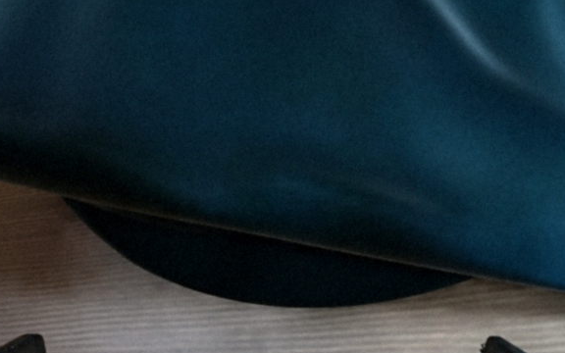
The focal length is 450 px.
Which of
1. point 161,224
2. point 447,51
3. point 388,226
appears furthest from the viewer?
point 161,224

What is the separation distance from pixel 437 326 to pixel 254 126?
75 mm

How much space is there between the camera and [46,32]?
122mm

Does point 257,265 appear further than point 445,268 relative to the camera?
Yes

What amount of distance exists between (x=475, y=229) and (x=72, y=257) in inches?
5.53

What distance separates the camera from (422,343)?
4.84 inches

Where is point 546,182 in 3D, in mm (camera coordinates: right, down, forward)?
(64, 2, 108)

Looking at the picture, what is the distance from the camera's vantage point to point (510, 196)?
10.6 centimetres

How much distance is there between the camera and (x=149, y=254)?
154mm

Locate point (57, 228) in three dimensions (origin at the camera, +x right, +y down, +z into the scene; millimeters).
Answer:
(-89, 21, 178)

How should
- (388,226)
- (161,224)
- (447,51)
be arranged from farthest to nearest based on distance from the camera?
(161,224), (447,51), (388,226)

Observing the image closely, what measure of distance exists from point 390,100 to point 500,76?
0.104ft

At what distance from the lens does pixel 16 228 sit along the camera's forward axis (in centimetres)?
18.3

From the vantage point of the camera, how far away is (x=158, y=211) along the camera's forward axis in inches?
4.18

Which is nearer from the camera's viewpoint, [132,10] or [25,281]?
[132,10]

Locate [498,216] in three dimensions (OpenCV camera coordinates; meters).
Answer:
(0.051, 0.009, 0.104)

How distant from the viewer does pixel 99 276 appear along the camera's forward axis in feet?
0.525

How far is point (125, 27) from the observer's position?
0.120 meters

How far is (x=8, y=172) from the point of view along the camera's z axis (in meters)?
0.107

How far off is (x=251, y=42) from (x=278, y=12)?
0.014m

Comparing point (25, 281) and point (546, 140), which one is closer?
point (546, 140)

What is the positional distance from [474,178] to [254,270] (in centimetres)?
6.8

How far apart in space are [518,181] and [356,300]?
55mm
